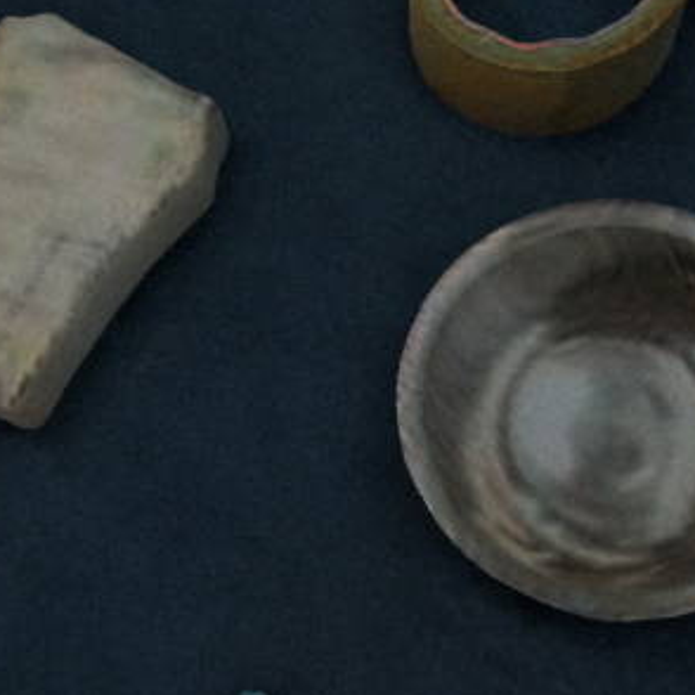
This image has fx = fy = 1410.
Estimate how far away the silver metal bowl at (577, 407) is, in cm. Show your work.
Actual size ≈ 13.4 cm
Edge pixels: (625, 198), (625, 621)
Size in pixels = 621 − 198 = 423 px
Distance from the camera = focal length × actual size / size in pixels = 1410 × 13.4 / 423 = 44.7 cm
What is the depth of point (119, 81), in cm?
51.4
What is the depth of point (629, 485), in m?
0.469
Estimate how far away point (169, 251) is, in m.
0.531
